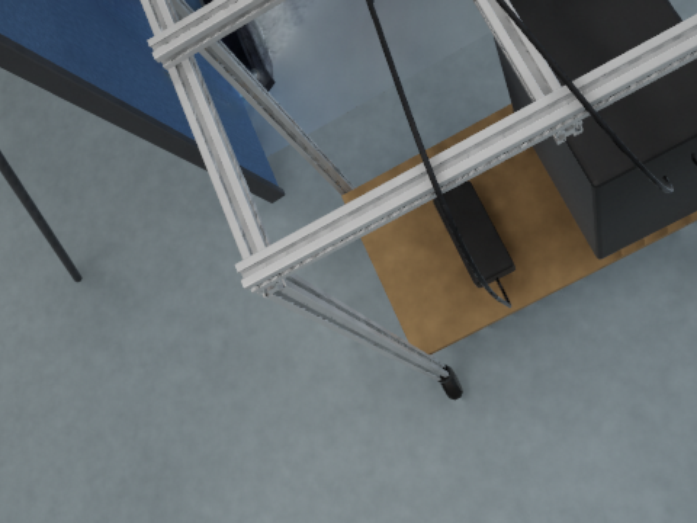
- the point at (619, 209) depth estimate (centimetres): 85.8
- the point at (397, 284) or the point at (243, 21) in front: point at (243, 21)
- sensor-to-point at (92, 87) distance (centimetres): 96.8
- camera range to the point at (540, 236) (centimetres): 106.7
- distance from camera to the point at (492, 247) (centimetres): 104.6
